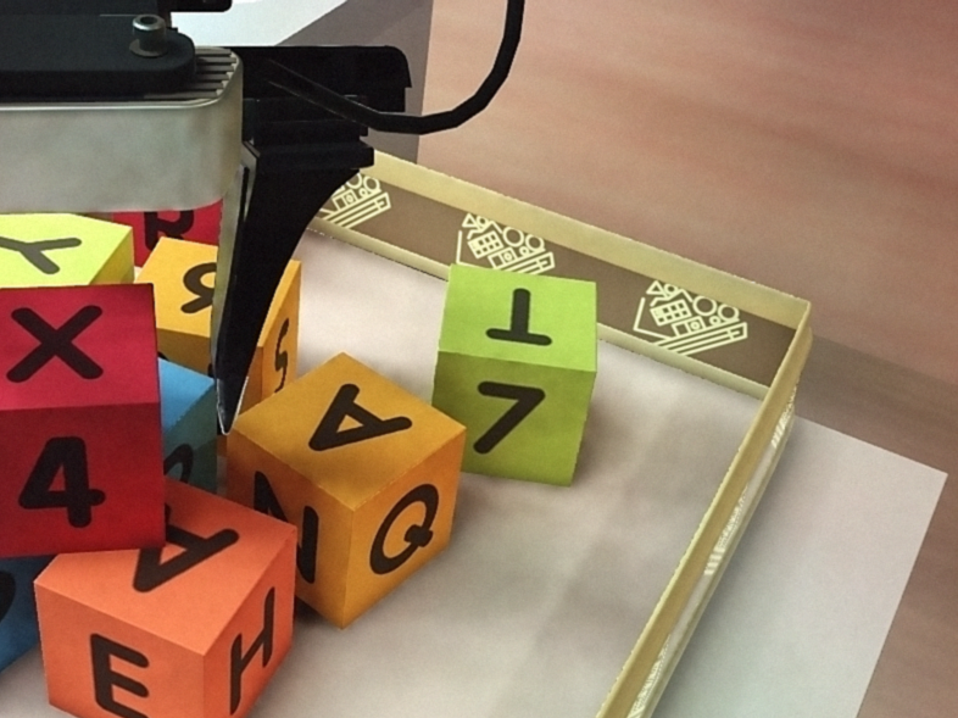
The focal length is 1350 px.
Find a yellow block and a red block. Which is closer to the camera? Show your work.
Yellow block: pixel (312, 443), depth ≈ 38.6 cm
Red block: pixel (20, 471), depth ≈ 32.8 cm
Compare the depths: 32.8 < 38.6
Closer: red block
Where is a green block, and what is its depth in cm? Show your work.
Position in the image: (512, 422)
Endpoints: (500, 477), (529, 274)
Size in the image = √((529 − 500)² + (477 − 274)²) = 205 px
Actual size ≈ 7.0 cm
Distance = focal length × actual size ÷ size in the image = 1350 × 7.0 ÷ 205 = 46.1 cm
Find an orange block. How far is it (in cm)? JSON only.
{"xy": [184, 686], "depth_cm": 33.7}
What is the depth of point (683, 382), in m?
0.500
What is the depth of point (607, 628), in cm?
40.5
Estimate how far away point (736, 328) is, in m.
0.484
